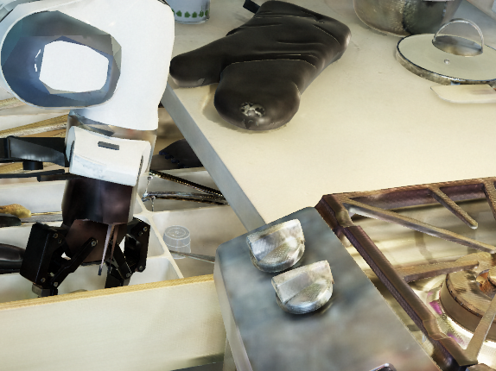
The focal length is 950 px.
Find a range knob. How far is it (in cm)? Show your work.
Pixel: (285, 249)
Edge pixels: (250, 257), (304, 239)
Span in the image = sqrt((304 - 250)^2 + (257 - 239)^2) = 57 px
Actual span ≈ 5.4 cm
Distance = focal length * actual span / span in the image = 950 * 5.4 / 57 = 90.0 cm
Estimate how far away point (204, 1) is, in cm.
138.0
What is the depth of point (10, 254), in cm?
110.3
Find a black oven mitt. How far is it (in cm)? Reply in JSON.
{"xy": [275, 82], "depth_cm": 115.6}
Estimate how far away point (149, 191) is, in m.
1.254
